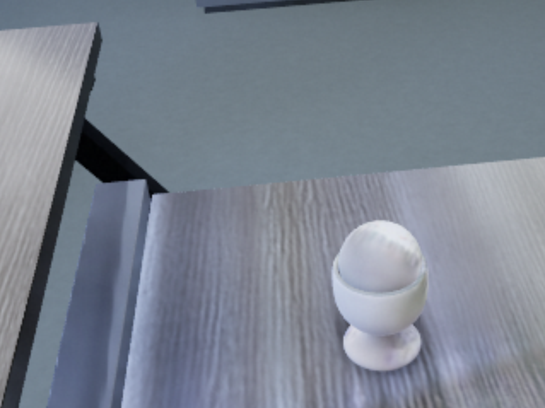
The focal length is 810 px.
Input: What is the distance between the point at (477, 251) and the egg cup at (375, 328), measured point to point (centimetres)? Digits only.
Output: 12.8
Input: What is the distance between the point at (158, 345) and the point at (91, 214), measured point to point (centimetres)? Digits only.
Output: 12.9
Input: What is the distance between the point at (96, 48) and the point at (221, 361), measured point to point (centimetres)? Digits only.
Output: 20.0
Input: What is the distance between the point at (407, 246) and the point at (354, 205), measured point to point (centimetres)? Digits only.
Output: 16.1
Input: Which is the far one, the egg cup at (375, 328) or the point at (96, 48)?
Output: point at (96, 48)
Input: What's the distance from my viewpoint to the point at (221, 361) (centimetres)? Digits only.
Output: 44.1
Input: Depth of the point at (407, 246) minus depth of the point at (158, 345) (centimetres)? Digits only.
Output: -6.6
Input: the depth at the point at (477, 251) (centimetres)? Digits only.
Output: 49.7
